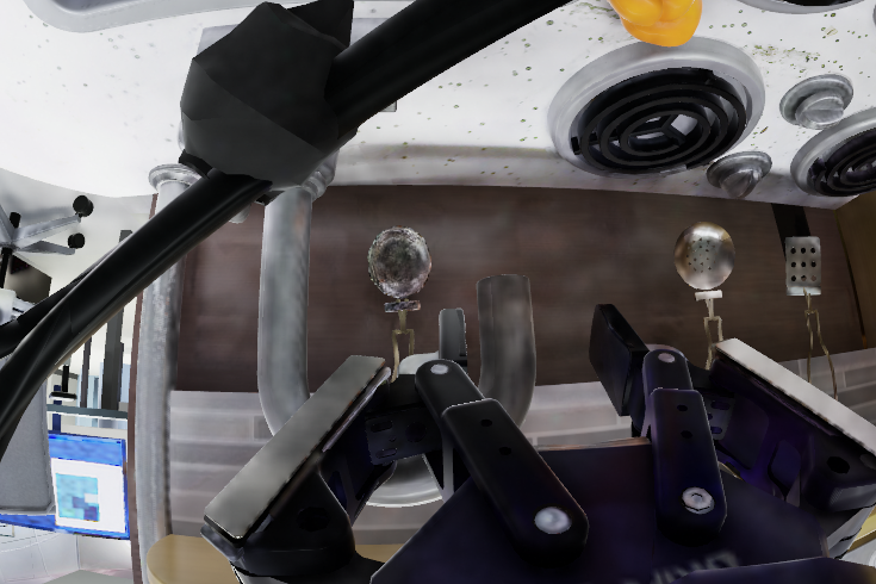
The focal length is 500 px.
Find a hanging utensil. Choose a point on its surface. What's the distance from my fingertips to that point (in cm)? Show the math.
Where the fingertips would meet: at (526, 327), depth ≈ 17.1 cm
Hanging utensil: at (395, 250), depth ≈ 28.1 cm
Ahead = object depth - fingertip depth = 28.1 - 17.1 = 11.0 cm
Right of the fingertips ≈ -5.6 cm
Down from the fingertips ≈ -3.4 cm
Total distance = √(ahead² + right² + down²) = √(11.0² + (-5.6)² + (-3.4)²) = 12.8 cm
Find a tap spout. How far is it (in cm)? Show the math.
Location: (281, 348)
Edge pixels: (258, 311), (307, 311)
Size in the image = 307 - 258 = 49 px
True size ≈ 1.8 cm
Depth = focal length × true size / size in the image = 500 × 1.8 / 49 = 18.4 cm
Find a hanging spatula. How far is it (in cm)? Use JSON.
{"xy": [799, 258], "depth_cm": 29.9}
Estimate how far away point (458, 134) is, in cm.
29.2
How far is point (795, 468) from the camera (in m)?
0.094
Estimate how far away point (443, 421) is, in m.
0.101
